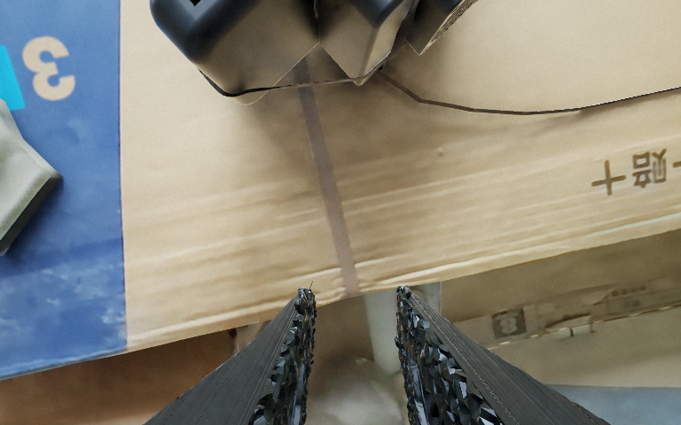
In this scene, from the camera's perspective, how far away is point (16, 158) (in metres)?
0.160

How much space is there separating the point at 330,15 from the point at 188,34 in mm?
57

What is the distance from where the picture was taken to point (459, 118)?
0.172 m

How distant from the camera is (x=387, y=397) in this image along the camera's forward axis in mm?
290

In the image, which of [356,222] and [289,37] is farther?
[356,222]

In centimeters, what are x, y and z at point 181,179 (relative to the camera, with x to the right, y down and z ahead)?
(-9.2, -1.9, 17.0)

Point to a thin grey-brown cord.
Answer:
[379, 74]

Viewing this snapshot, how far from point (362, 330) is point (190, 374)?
0.492ft

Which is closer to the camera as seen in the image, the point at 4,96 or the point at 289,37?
the point at 289,37

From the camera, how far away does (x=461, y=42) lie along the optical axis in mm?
170

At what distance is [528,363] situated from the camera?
288 millimetres

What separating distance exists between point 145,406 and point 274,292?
0.516ft

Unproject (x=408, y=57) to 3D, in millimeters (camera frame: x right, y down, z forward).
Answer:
(39, -90, 170)

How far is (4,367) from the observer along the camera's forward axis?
7.08 inches

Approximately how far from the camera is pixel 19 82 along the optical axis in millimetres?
162

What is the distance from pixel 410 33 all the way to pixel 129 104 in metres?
0.155

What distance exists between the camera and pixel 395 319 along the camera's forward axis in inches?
11.24

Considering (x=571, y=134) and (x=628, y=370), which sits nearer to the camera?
(x=571, y=134)
